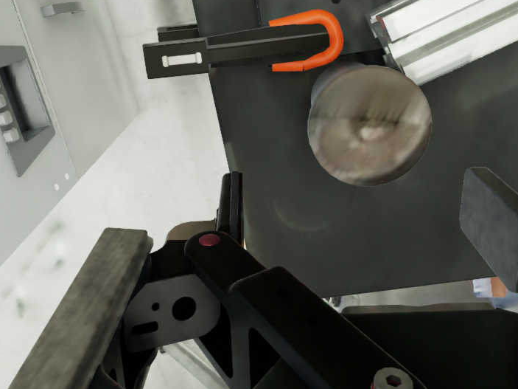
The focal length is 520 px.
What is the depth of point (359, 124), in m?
0.24
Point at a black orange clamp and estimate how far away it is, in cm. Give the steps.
Position in the image: (314, 28)
Opposite edges: (144, 58), (343, 36)
Apparent size = √((343 − 144)² + (58 − 36)²) = 200 px
Real size ≈ 10.6 cm
Depth = focal length × real size ÷ apparent size = 520 × 10.6 ÷ 200 = 27.6 cm
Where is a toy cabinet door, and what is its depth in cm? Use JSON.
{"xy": [57, 38], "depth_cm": 70.8}
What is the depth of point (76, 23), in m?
0.79
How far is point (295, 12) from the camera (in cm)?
28.8
